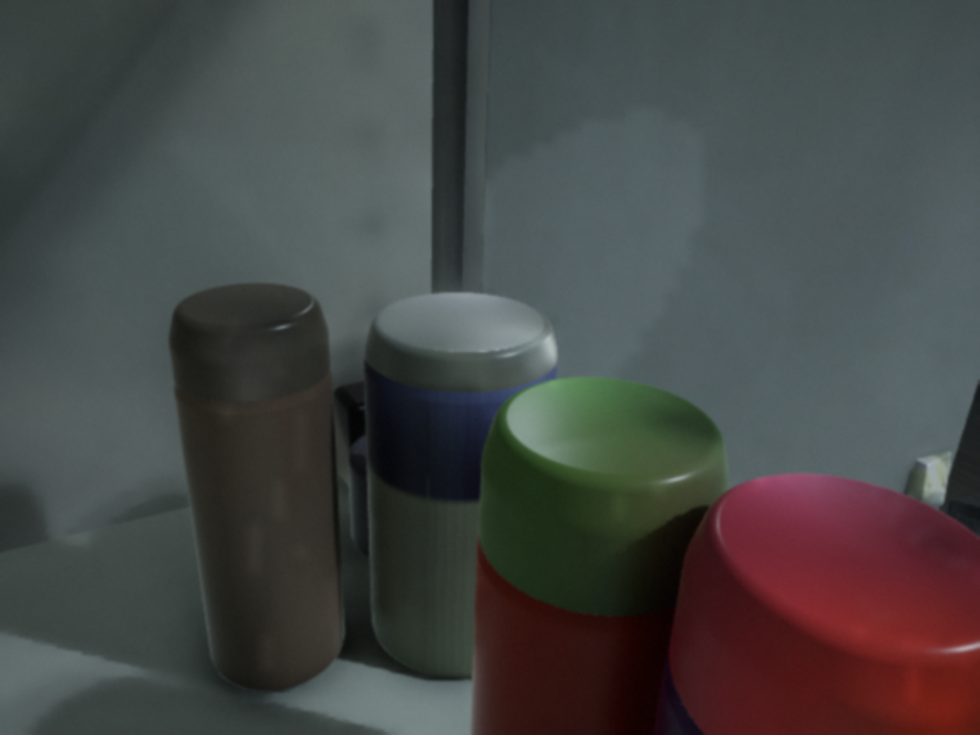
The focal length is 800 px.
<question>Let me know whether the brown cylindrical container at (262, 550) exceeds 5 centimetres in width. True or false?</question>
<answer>false</answer>
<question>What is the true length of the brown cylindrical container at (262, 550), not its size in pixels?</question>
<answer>11.2 centimetres</answer>
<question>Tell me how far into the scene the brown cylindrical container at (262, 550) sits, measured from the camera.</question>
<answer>20.4 centimetres</answer>
